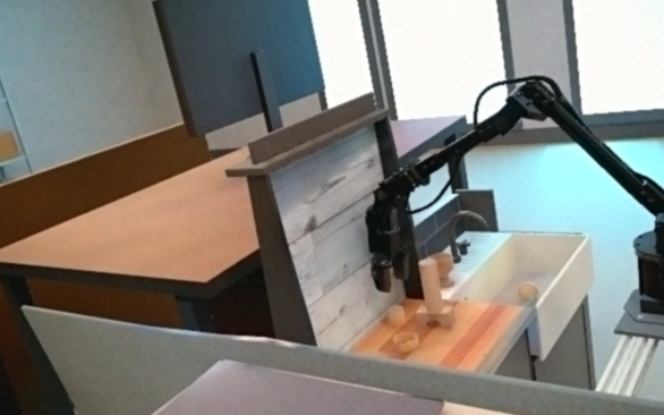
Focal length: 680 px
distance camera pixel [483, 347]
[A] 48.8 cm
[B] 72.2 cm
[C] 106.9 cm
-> C
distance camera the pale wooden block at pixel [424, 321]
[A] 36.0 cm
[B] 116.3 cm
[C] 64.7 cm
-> B
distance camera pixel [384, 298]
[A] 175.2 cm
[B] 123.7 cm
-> B
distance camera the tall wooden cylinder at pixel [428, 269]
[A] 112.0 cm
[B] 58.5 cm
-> A
